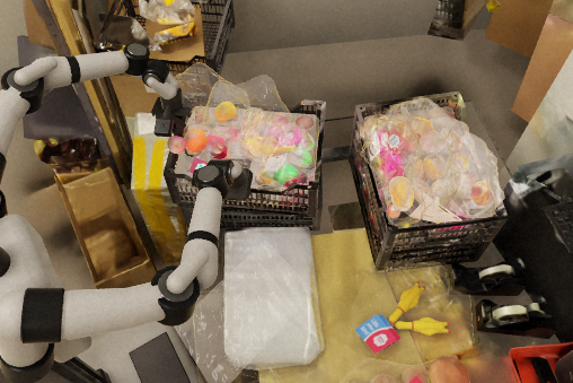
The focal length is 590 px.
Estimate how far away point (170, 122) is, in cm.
144.8
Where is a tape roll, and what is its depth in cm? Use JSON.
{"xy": [494, 273], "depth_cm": 147.1}
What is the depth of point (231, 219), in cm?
167.2
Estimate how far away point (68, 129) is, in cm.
265.7
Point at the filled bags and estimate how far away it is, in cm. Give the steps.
Pixel: (440, 185)
Opposite edges: (374, 174), (490, 150)
Span in pixels = √((490 − 374)² + (174 − 150)²) = 118 px
Real span ≈ 27.5 cm
Depth = focal length × real span ÷ span in pixels = 590 × 27.5 ÷ 118 = 137.5 cm
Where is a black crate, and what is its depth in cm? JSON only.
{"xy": [313, 190], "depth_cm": 142.2}
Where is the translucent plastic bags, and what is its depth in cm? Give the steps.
Pixel: (293, 350)
Opposite edges: (276, 332), (315, 368)
Span in pixels = √((315 − 276)² + (368 − 332)²) = 53 px
Real span ≈ 12.9 cm
Depth = focal length × real span ÷ span in pixels = 590 × 12.9 ÷ 53 = 143.6 cm
